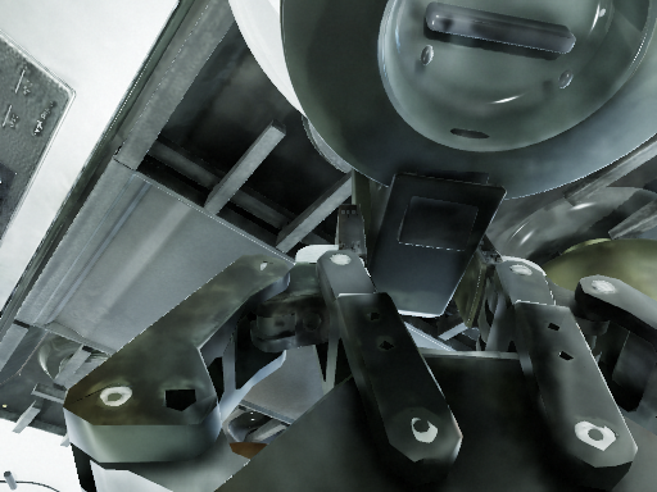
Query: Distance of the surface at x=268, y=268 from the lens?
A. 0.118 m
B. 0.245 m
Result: A.
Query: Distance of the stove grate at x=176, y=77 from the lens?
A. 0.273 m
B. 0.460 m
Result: A.
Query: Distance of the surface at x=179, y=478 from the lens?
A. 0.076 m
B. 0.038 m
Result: A.
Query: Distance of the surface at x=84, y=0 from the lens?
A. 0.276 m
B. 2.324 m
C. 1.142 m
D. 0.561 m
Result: A.
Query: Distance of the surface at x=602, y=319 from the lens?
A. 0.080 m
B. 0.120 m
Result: B.
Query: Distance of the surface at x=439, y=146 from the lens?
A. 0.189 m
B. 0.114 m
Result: B.
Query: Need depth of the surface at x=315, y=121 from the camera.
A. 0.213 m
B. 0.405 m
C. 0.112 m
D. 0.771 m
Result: C.
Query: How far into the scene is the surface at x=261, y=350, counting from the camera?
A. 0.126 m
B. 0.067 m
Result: A.
